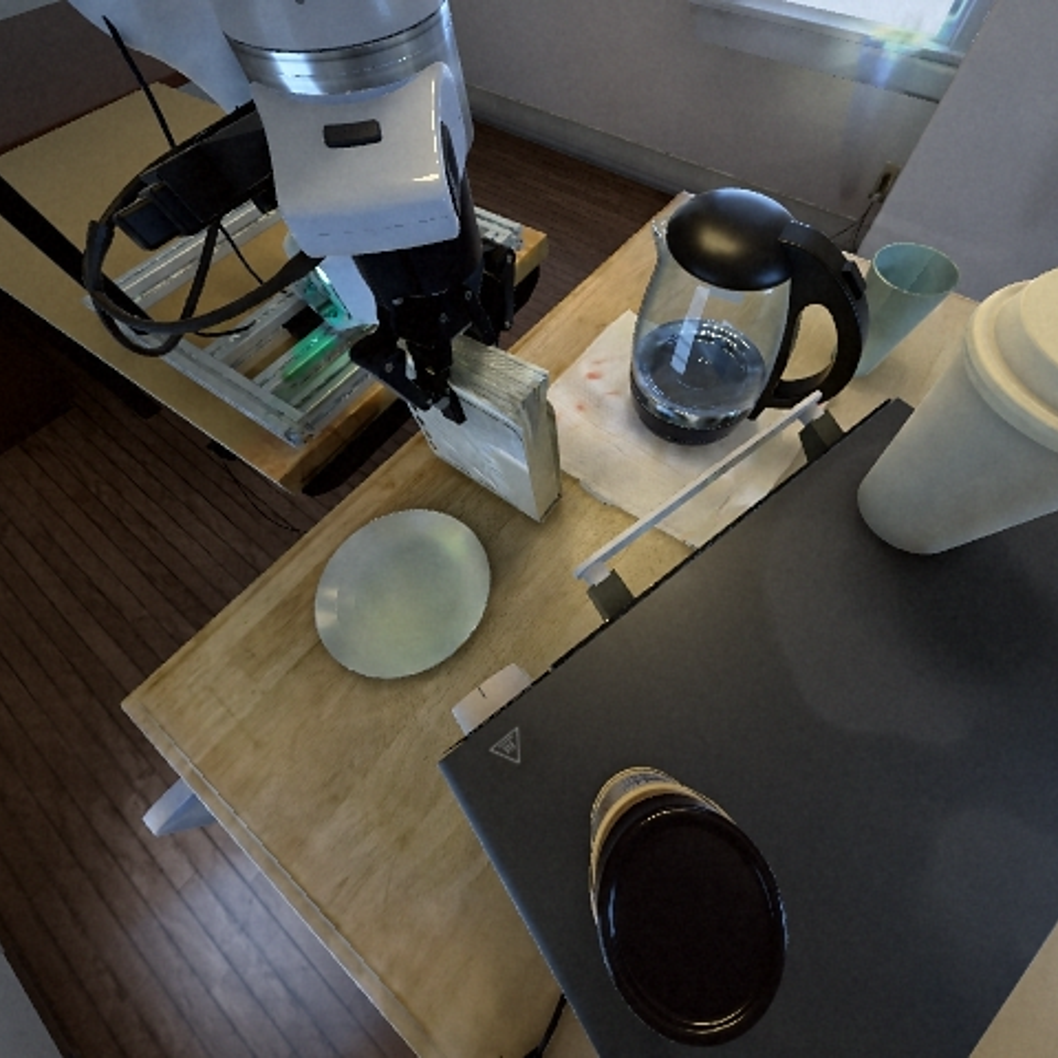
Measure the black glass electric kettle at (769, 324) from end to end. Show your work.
Actual size ≈ 19.6 cm
Edges: (641, 302), (866, 342)
Apparent size = sqrt((866 - 641)^2 + (342 - 302)^2) = 229 px
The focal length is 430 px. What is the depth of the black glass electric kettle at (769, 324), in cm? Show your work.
Depth = focal length * actual size / apparent size = 430 * 19.6 / 229 = 36.8 cm
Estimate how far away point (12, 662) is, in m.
1.28
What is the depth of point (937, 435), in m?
0.18
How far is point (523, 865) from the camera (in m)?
0.18
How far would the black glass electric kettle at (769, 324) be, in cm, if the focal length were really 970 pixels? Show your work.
Depth = focal length * actual size / apparent size = 970 * 19.6 / 229 = 83.0 cm
